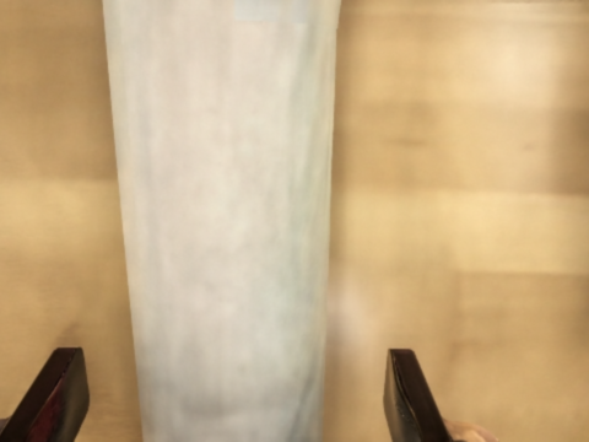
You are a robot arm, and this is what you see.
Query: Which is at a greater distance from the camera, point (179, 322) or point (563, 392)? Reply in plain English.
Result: In this photo, of point (179, 322) and point (563, 392), the more distant one is point (563, 392).
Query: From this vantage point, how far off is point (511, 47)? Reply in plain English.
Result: The depth at point (511, 47) is 15.4 centimetres.
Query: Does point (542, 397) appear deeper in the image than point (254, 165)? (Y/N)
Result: Y
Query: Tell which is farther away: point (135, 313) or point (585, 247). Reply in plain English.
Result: Between point (135, 313) and point (585, 247), the more distant from the lens is point (585, 247).
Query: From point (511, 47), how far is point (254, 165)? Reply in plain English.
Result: As the crow flies, point (511, 47) to point (254, 165) is 9.2 centimetres.
